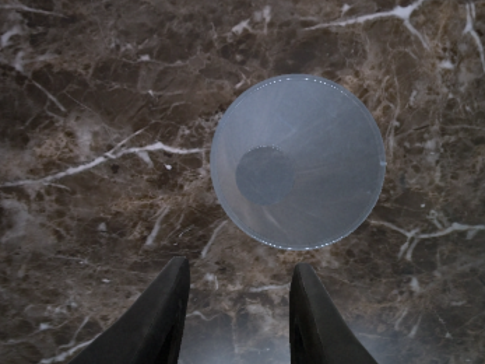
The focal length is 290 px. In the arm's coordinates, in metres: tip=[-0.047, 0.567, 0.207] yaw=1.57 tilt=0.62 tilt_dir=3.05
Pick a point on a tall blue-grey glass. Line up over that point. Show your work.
Tall blue-grey glass: at (288, 182)
Where the gripper would land: (235, 220)
Offset right in the image ≈ 0.049 m
Offset up in the image ≈ 0.039 m
Image right, in the arm's axes = (cos(yaw), sin(yaw)) = (cos(1.57), sin(1.57)) = (0.001, 1.000)
Image up, in the arm's axes = (-sin(yaw), cos(yaw)) = (-1.000, 0.001)
Move = offset right × image right + offset up × image up = 0.049 × (0.001, 1.000) + 0.039 × (-1.000, 0.001) = (-0.039, 0.049) m
Target = tip + move = (-0.047, 0.567) + (-0.039, 0.049) = (-0.086, 0.616) m
Length of the move = √((-0.039)² + 0.049²) = 0.063 m
Already lined up (within 0.02 m)? 0.063 ≥ 0.02, so no
